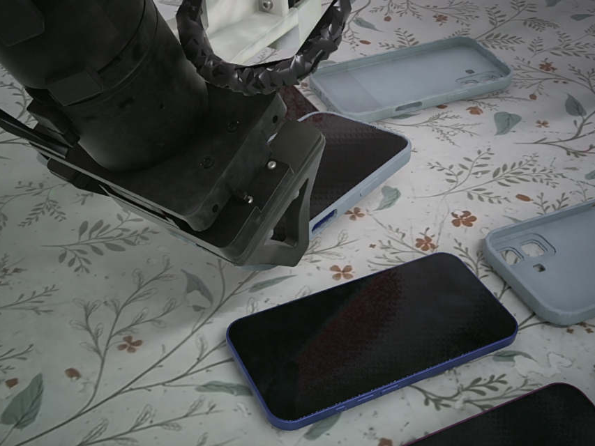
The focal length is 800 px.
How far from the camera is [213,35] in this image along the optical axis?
1.129 feet

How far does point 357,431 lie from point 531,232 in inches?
7.24

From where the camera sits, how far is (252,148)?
31.7cm

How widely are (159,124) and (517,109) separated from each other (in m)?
0.378

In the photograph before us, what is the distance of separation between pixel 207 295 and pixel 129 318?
46 millimetres

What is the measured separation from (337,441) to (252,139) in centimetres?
15.6

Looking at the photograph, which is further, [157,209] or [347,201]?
[347,201]

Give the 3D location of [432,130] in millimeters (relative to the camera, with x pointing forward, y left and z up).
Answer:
(583, -98, 67)

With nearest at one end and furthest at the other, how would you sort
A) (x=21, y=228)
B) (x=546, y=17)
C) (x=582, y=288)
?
(x=582, y=288) < (x=21, y=228) < (x=546, y=17)

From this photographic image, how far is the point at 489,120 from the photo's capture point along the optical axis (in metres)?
0.595

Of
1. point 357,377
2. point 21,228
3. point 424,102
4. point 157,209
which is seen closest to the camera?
point 157,209

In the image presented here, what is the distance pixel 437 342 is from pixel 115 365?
0.168m

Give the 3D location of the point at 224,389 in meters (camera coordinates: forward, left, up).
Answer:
(0.402, 0.037, -0.084)

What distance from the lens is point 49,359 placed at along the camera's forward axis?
41.3 centimetres

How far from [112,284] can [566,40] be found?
455 mm

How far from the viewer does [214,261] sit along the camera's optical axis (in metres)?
0.473

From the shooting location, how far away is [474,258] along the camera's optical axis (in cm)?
48.0

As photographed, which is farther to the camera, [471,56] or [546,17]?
[546,17]

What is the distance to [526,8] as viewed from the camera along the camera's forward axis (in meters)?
0.738

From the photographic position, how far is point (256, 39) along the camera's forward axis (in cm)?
34.0

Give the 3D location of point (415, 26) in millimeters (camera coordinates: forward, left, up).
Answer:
(708, -104, 173)

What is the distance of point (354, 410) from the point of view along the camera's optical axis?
394 millimetres

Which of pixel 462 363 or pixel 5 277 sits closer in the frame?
pixel 462 363
